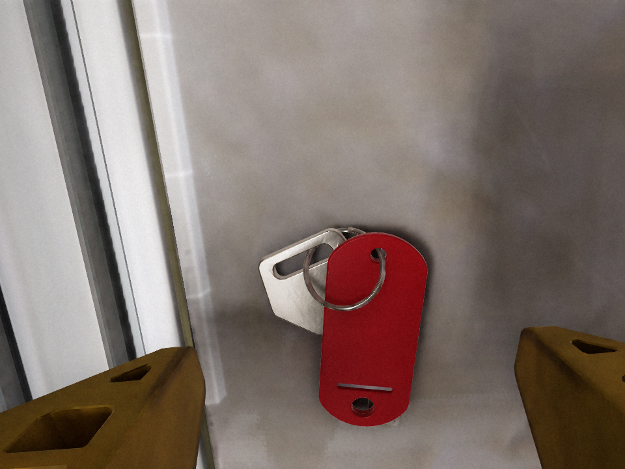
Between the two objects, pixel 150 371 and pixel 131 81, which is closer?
pixel 150 371

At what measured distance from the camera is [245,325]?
0.386ft

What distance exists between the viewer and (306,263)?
4.23 inches

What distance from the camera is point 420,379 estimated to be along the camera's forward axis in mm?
120

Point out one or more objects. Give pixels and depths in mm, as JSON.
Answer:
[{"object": "red key tag", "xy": [338, 296], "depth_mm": 107}]

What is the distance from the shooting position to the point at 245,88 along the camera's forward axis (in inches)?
4.07

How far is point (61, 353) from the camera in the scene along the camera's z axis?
0.395ft

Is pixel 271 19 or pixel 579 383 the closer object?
pixel 579 383

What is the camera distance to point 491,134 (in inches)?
4.10

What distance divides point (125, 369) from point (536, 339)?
71 millimetres

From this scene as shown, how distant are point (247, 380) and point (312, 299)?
29 millimetres

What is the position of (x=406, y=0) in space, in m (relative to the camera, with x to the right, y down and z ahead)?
(0.019, -0.047, 0.098)

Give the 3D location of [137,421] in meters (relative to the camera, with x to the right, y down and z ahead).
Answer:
(-0.024, 0.025, 0.067)

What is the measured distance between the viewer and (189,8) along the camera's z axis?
100 mm

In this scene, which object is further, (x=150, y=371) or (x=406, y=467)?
(x=406, y=467)

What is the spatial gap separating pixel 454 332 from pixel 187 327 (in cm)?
6.5

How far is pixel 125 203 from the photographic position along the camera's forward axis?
0.361ft

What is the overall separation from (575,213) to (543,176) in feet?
0.039
